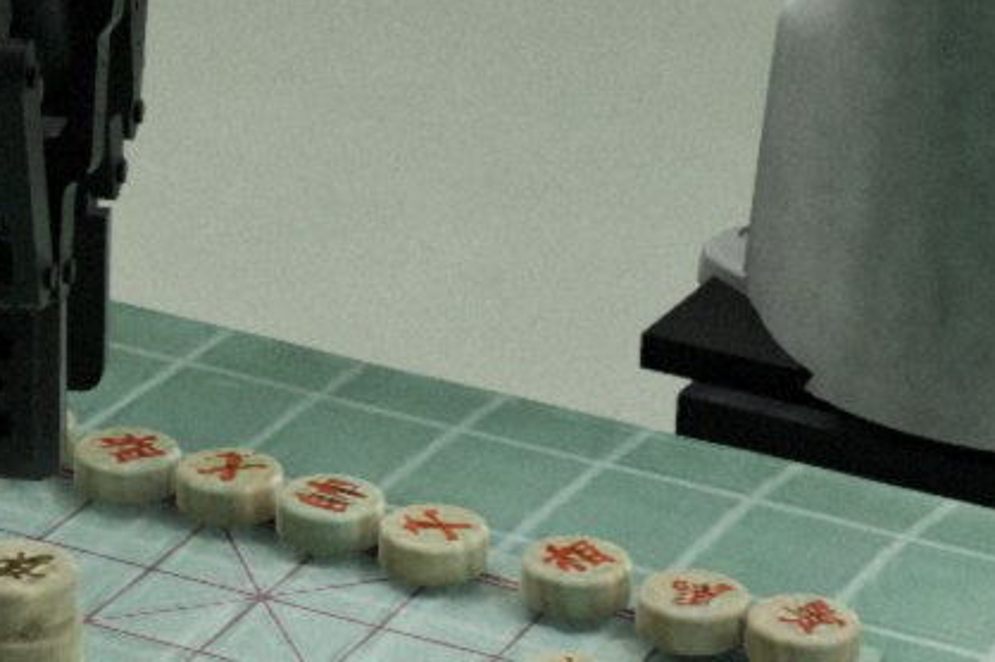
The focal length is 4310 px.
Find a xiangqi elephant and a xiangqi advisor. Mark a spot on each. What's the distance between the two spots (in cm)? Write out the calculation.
Xiangqi elephant: pixel (558, 591), depth ≈ 96.0 cm
Xiangqi advisor: pixel (405, 534), depth ≈ 97.8 cm
Gap in the image plane ≈ 3.6 cm
Depth gap = 97.8 − 96.0 = 1.8 cm
Distance = √(gap in the image plane² + depth gap²) = √(3.6² + 1.8²) = 4.0 cm
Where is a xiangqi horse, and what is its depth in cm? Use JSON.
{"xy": [672, 627], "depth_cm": 94.6}
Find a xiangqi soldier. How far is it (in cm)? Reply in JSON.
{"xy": [15, 594], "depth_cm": 85.5}
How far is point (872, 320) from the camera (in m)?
1.07
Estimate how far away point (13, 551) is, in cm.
87.2
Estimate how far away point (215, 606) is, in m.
0.97
